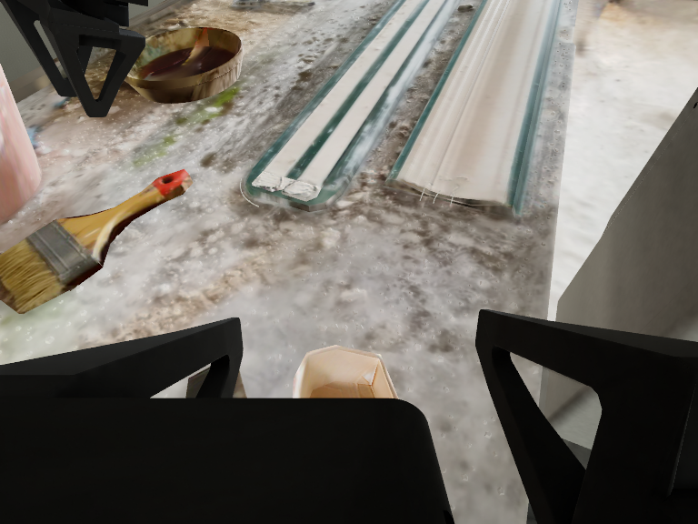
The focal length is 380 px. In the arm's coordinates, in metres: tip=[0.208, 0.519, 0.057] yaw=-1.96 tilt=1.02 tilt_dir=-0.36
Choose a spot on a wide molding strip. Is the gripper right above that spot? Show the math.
Wide molding strip: pixel (453, 152)
Where the gripper would land: (365, 445)
Offset right in the picture ~ 0.119 m
Offset up in the picture ~ 0.343 m
Picture right, in the arm's axes = (cos(yaw), sin(yaw)) = (cos(-1.96), sin(-1.96)) = (-0.379, -0.925)
Picture up, in the arm's axes = (-sin(yaw), cos(yaw)) = (0.925, -0.379)
Move = offset right * picture right + offset up * picture up = 0.119 * (-0.379, -0.925) + 0.343 * (0.925, -0.379) = (0.272, -0.240) m
New position = tip + move = (0.208, 0.519) + (0.272, -0.240) = (0.480, 0.279) m
Length of the move = sqrt(0.272**2 + (-0.240)**2) = 0.363 m
Lined up (within 0.02 m)? 0.363 >= 0.02, so no
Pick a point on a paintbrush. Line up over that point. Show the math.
Paintbrush: pixel (85, 236)
Where the gripper would land: (365, 445)
Offset right in the picture ~ -0.294 m
Offset up in the picture ~ 0.217 m
Picture right, in the arm's axes = (cos(yaw), sin(yaw)) = (cos(-1.96), sin(-1.96)) = (-0.379, -0.925)
Picture up, in the arm's axes = (-sin(yaw), cos(yaw)) = (0.925, -0.379)
Move = offset right * picture right + offset up * picture up = -0.294 * (-0.379, -0.925) + 0.217 * (0.925, -0.379) = (0.312, 0.190) m
New position = tip + move = (0.208, 0.519) + (0.312, 0.190) = (0.520, 0.709) m
Length of the move = sqrt(0.312**2 + 0.190**2) = 0.365 m
Already lined up (within 0.02 m)? 0.365 >= 0.02, so no
